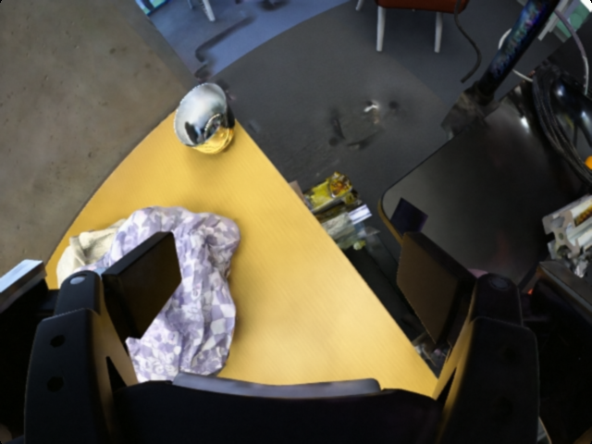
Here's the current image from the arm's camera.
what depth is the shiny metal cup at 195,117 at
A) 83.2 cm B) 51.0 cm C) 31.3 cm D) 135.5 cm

C)

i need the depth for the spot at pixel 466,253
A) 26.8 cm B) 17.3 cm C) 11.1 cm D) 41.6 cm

B)

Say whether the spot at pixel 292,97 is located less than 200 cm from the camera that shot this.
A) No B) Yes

B)

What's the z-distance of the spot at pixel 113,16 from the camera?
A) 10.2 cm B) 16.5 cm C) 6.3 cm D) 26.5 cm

B)

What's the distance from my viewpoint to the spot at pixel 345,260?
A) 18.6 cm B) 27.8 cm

B)

